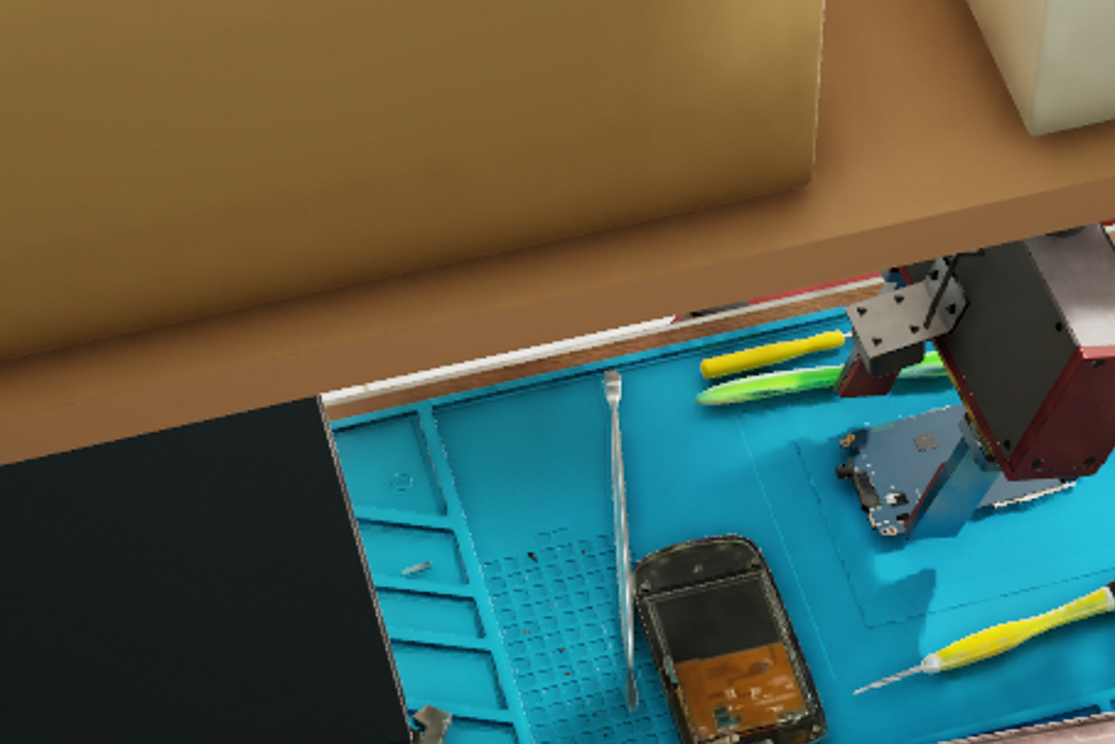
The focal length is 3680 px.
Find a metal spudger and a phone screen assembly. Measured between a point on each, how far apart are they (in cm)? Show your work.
Metal spudger: at (620, 504), depth ≈ 154.8 cm
Phone screen assembly: at (725, 691), depth ≈ 148.8 cm
Difference across the image ≈ 8.2 cm
Depth difference = 154.8 - 148.8 = 6.0 cm
Distance = √(difference across the image² + depth difference²) = √(8.2² + 6.0²) = 10.2 cm
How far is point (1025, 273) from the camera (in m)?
1.417
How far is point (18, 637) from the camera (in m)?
1.083
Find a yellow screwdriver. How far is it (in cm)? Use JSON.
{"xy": [1057, 617], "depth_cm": 150.5}
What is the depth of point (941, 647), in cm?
150.8
